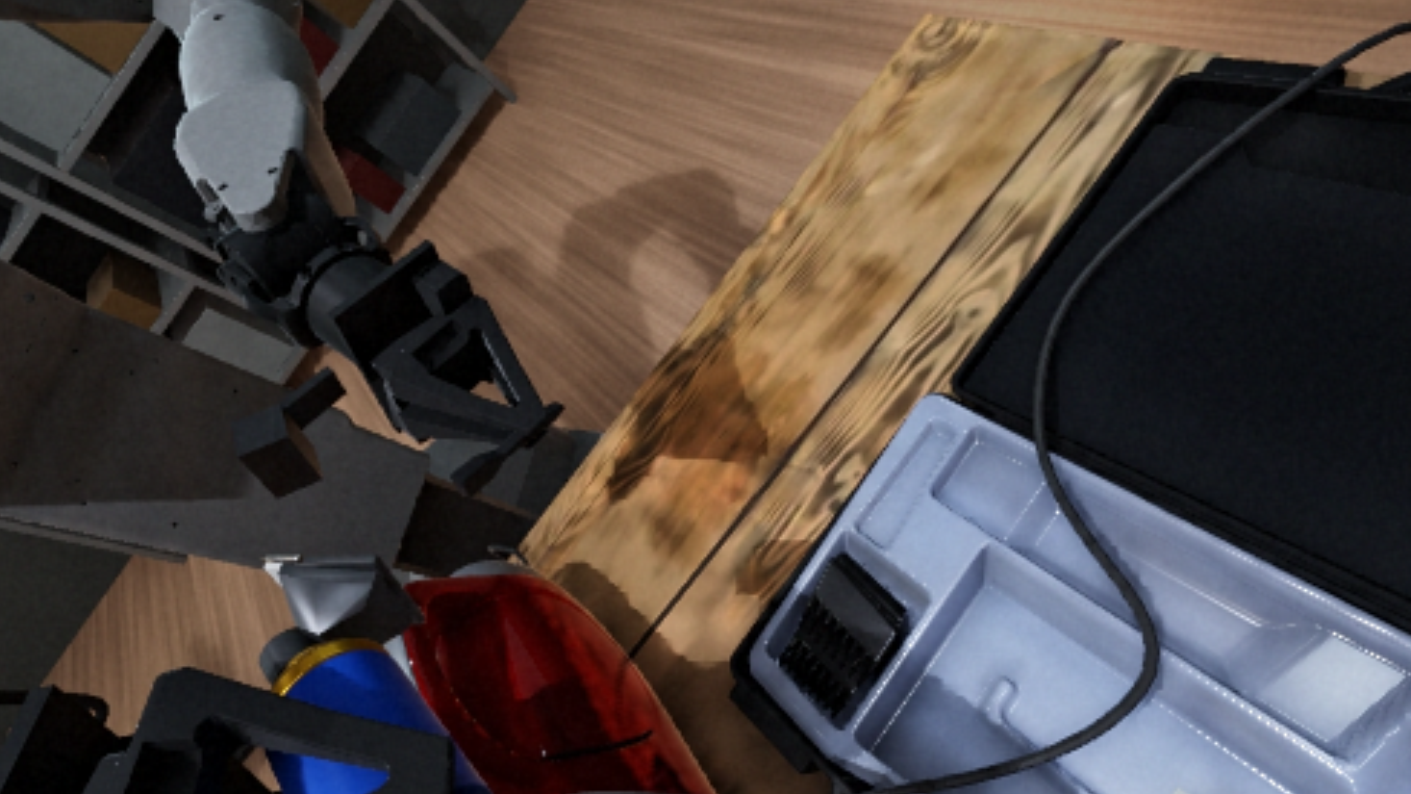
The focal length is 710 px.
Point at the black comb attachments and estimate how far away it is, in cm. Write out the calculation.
Pixel: (841, 604)
Endpoints: (808, 684), (874, 580)
Apparent size = √((874 - 808)² + (684 - 580)²) = 123 px
True size ≈ 7.3 cm
Distance from the camera = focal length · true size / apparent size = 710 · 7.3 / 123 = 42.1 cm
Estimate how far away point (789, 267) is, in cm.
57.4
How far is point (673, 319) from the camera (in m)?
1.633
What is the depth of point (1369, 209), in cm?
34.8
